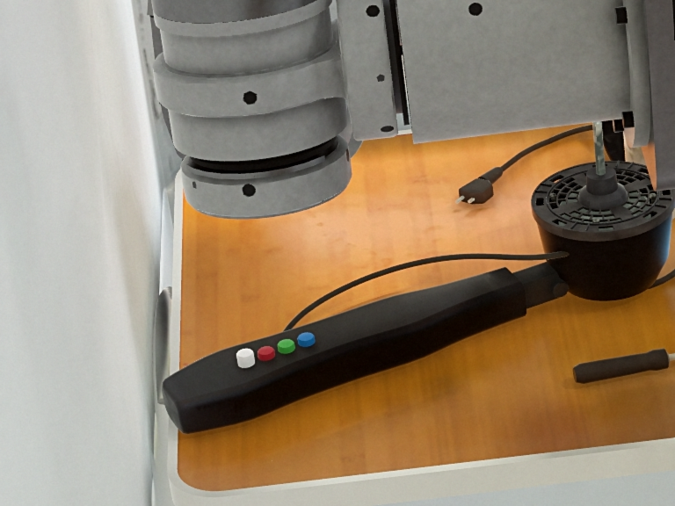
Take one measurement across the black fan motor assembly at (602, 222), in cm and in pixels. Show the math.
True span ≈ 13.6 cm
Opposite edges: (550, 175), (659, 274)
Span in pixels = sqrt((659 - 550)^2 + (274 - 175)^2) = 147 px
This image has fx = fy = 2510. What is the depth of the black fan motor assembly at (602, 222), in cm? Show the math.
Distance from the camera = focal length * true span / span in pixels = 2510 * 13.6 / 147 = 232.2 cm
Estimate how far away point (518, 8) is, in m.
1.455
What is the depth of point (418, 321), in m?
2.180
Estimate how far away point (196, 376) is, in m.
2.148
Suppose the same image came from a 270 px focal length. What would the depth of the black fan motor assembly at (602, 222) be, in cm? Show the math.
Distance from the camera = focal length * true span / span in pixels = 270 * 13.6 / 147 = 25.0 cm
